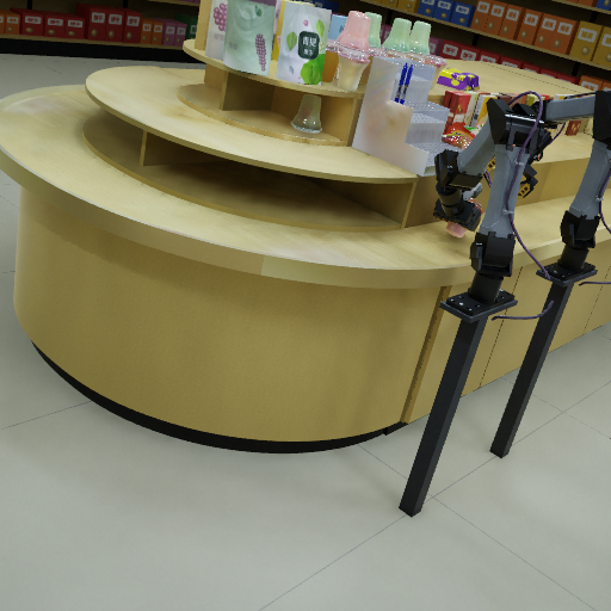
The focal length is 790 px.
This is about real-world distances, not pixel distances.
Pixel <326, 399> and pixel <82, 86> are 1.50 metres apart.
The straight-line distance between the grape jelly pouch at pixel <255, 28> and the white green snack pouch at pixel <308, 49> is 0.15 metres.
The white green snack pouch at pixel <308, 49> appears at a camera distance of 2.05 metres.
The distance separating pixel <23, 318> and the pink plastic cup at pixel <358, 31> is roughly 1.23 metres.
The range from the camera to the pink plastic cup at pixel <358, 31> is 2.10 metres.
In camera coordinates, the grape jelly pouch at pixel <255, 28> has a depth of 2.00 metres.
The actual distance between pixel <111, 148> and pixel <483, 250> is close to 1.08 metres.
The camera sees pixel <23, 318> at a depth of 2.26 metres.
